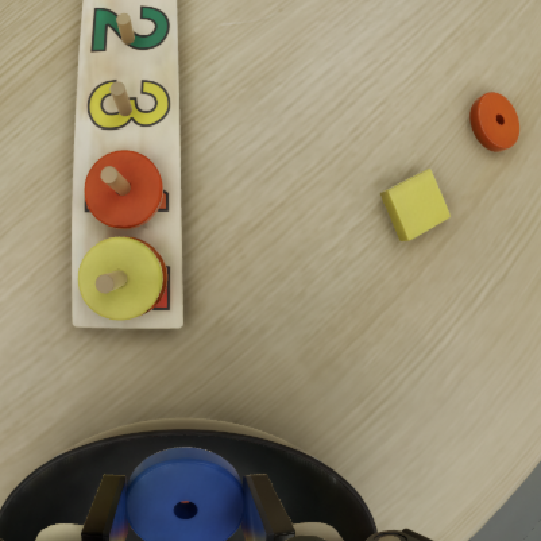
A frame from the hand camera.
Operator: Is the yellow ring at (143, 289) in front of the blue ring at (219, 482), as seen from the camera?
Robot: No.
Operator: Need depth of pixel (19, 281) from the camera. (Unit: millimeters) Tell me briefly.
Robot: About 199 millimeters.
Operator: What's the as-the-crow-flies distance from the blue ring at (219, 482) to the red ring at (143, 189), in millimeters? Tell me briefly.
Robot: Best guess: 128 millimeters.
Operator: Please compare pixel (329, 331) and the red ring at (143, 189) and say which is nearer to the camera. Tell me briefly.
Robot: the red ring at (143, 189)
